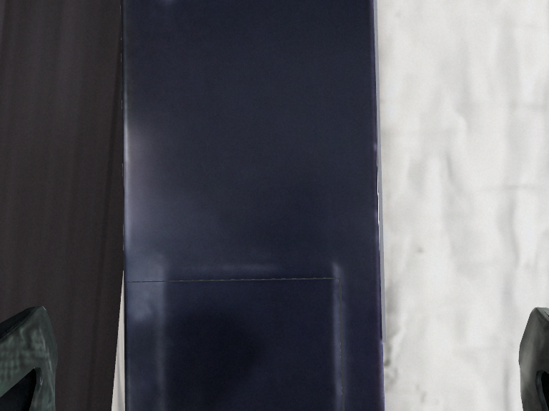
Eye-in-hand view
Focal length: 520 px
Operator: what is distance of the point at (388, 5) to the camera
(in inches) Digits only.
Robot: 6.3
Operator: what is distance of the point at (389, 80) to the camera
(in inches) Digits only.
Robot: 6.2
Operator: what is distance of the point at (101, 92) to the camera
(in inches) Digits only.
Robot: 25.4
